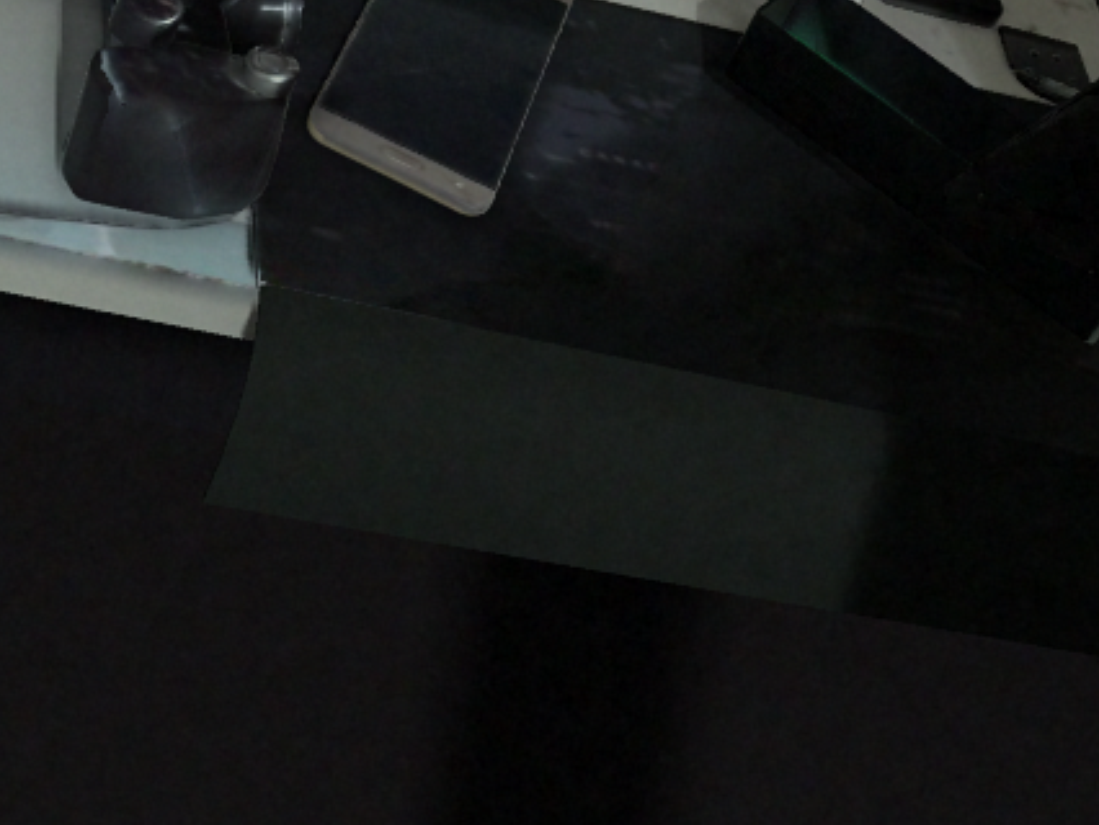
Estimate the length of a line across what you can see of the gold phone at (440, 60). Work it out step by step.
Real size ~ 7.1 cm
Edges: (359, 20), (529, 105)
Apparent size = sqrt((529 - 359)**2 + (105 - 20)**2) = 190 px
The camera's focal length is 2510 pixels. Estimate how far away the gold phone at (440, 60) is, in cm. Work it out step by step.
Depth = focal length * real size / apparent size = 2510 * 7.1 / 190 = 93.8 cm
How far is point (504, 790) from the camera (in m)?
1.649
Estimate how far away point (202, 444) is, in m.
1.744
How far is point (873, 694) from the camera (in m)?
1.852
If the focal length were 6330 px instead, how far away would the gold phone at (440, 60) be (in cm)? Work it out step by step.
Depth = focal length * real size / apparent size = 6330 * 7.1 / 190 = 236.5 cm
